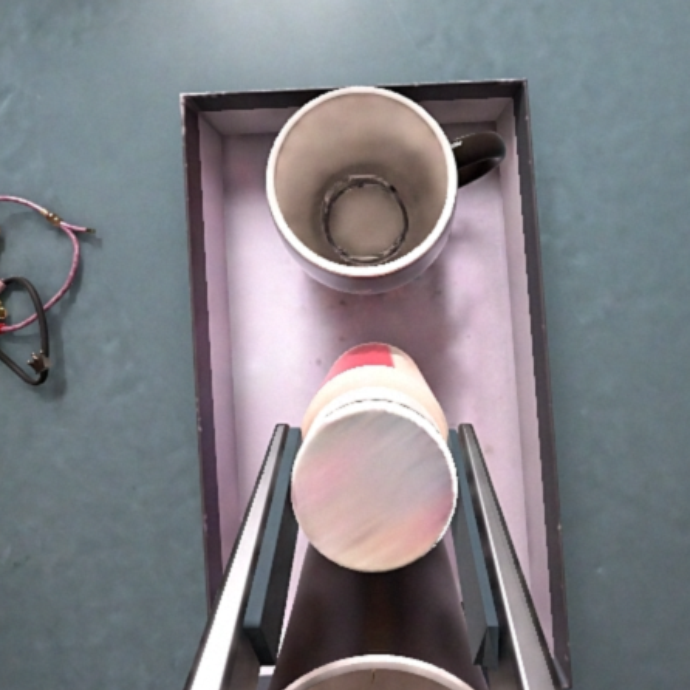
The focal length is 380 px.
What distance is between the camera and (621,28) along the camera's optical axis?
0.595 feet

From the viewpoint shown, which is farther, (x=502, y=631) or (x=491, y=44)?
(x=491, y=44)

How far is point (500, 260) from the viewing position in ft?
0.676

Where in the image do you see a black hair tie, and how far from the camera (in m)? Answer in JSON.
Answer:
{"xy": [44, 362], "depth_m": 0.226}

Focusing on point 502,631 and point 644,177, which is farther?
point 644,177

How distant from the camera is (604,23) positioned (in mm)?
182

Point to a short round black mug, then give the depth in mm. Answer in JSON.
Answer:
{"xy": [294, 175], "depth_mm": 180}

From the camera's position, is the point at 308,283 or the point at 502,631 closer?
the point at 502,631

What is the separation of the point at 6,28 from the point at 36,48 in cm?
2.1

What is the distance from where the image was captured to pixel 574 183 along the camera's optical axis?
0.198 meters

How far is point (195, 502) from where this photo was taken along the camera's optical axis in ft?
0.804

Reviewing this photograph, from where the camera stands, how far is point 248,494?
23.9 centimetres

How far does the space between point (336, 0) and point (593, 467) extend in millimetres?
312

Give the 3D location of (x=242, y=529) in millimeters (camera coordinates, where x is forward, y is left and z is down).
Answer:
(90, 21, 37)

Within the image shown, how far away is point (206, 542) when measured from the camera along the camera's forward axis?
0.661 ft

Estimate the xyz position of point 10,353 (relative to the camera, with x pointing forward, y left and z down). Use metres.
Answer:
(0.241, 0.191, 0.000)

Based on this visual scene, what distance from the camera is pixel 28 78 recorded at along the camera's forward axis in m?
0.216

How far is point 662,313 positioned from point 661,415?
5.9 cm

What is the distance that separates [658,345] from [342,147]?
213 mm
